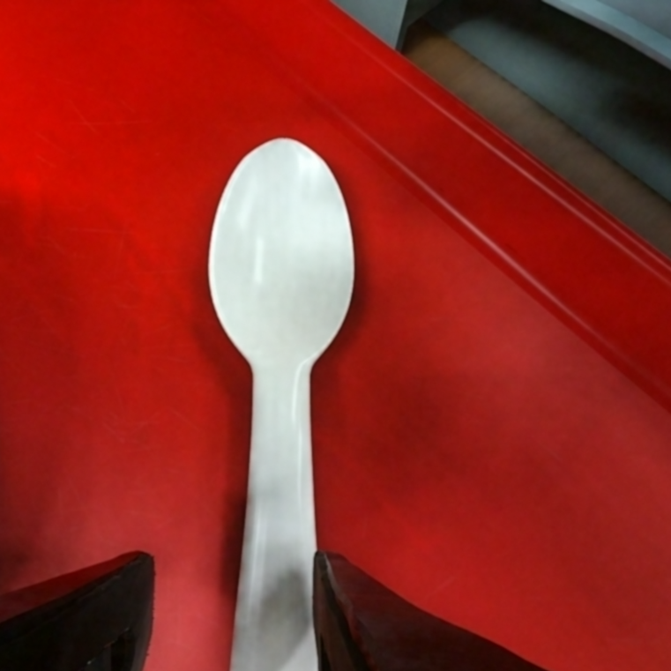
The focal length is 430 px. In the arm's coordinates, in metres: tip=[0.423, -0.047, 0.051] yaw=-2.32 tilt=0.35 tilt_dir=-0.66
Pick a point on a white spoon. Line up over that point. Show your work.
White spoon: pixel (281, 243)
Spot straight below the gripper: (240, 581)
Error right in the picture ≈ 0.007 m
Error up in the picture ≈ 0.073 m
Picture right, in the arm's axes = (cos(yaw), sin(yaw)) = (cos(-2.32), sin(-2.32)) = (-0.681, -0.732)
Picture up, in the arm's axes = (-sin(yaw), cos(yaw)) = (0.732, -0.681)
Move = error right · picture right + error up · picture up = 0.007 · (-0.681, -0.732) + 0.073 · (0.732, -0.681) = (0.049, -0.055) m
Target = tip + move = (0.423, -0.047) + (0.049, -0.055) = (0.472, -0.102) m
Distance to move = √(0.049² + (-0.055)²) = 0.074 m
Lined up before moving (within 0.02 m)? 0.074 ≥ 0.02, so no
